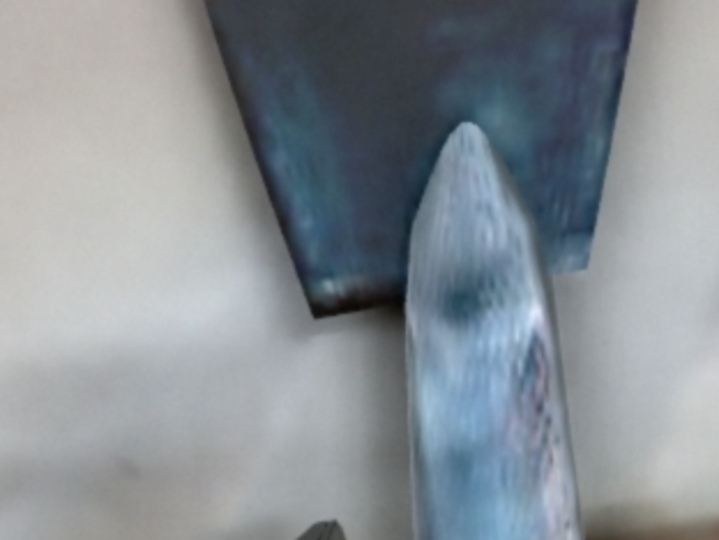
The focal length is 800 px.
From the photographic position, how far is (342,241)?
0.299 feet

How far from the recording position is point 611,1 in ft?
0.252

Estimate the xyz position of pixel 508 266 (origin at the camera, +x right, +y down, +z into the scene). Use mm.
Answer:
(16, 0, 84)

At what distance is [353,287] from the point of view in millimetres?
93

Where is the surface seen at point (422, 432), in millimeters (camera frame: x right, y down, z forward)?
(7, 19, 93)

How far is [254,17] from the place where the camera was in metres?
0.085

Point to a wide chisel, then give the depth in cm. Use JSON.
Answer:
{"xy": [450, 135], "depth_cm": 8.5}

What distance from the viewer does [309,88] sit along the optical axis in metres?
0.086

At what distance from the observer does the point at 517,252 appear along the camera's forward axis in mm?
84

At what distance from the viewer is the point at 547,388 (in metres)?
0.089

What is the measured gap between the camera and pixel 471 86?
8.3 centimetres

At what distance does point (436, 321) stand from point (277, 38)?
0.036 meters
